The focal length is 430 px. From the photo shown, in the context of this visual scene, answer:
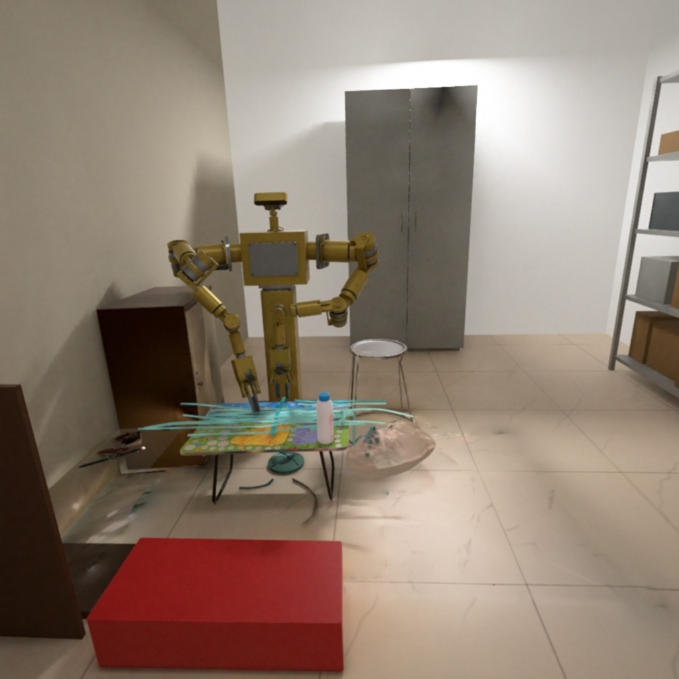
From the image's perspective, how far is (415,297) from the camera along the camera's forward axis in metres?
3.32

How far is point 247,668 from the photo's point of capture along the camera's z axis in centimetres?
110.0

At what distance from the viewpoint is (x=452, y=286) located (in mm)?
3275

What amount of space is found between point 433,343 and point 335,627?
2572 mm

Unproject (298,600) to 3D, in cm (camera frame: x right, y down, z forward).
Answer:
(-10.5, 67.3, 111.1)

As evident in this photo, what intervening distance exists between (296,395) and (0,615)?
53.74 inches

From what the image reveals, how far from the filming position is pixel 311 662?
3.563 ft

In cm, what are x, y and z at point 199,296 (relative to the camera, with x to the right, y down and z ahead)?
(-57.3, -17.5, 176.8)

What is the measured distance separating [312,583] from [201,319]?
4.333 ft

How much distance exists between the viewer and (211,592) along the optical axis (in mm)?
1142

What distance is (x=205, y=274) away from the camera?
1.78m

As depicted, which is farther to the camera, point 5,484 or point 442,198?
point 442,198

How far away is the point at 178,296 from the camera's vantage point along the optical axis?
201.2 centimetres

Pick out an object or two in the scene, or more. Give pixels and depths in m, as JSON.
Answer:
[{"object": "clear plastic bag", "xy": [388, 443], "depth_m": 1.864}, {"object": "white plastic bottle", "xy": [325, 407], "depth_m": 1.535}, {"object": "metal stool", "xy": [377, 351], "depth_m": 2.092}]

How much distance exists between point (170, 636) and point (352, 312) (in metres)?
2.55

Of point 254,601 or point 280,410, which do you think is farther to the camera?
point 280,410

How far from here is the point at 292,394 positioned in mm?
2257

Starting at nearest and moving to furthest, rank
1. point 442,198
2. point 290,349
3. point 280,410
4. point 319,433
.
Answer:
1. point 319,433
2. point 280,410
3. point 290,349
4. point 442,198
